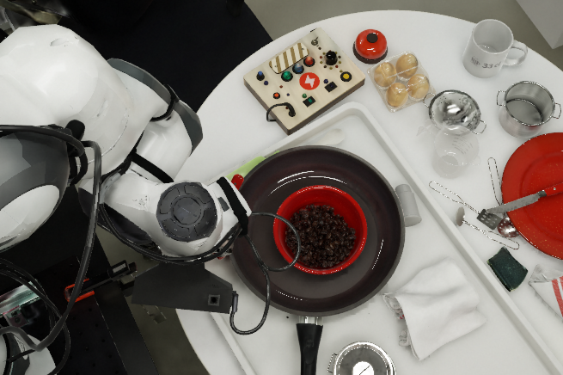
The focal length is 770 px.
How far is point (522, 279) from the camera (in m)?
1.370
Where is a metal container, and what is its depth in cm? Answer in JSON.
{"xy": [519, 111], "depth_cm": 153.9}
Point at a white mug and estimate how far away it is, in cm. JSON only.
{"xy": [485, 53], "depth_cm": 149.2}
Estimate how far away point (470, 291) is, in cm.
131.1
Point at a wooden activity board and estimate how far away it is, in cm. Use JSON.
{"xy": [321, 76], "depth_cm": 152.2}
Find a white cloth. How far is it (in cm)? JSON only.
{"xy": [453, 314], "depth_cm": 131.0}
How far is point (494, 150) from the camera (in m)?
1.499
